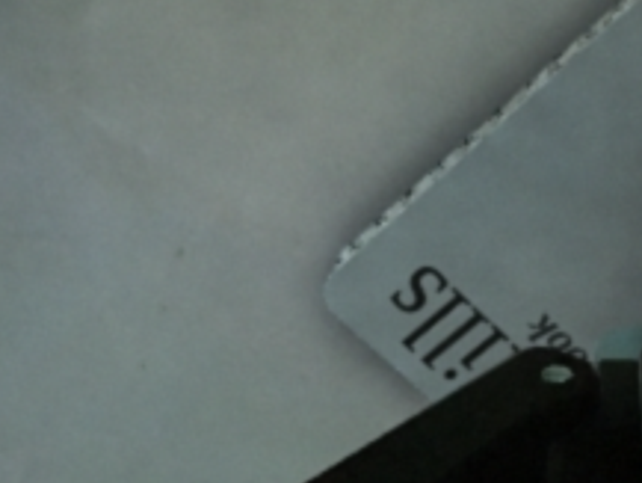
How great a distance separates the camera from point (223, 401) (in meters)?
0.256

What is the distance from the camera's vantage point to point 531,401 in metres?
0.109

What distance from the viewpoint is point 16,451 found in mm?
277

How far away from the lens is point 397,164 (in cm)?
21.7

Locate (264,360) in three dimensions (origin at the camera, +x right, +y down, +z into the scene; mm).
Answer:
(-13, 31, 248)

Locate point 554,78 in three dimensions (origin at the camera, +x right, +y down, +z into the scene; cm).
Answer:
(5.0, -3.5, 18.4)

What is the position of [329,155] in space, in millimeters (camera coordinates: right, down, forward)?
(4, -21, 220)

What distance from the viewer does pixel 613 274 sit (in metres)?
0.199

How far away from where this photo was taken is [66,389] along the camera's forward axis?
265 mm

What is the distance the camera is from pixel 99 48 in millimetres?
223

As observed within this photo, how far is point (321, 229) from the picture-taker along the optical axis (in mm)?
229

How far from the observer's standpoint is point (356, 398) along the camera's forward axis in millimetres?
247
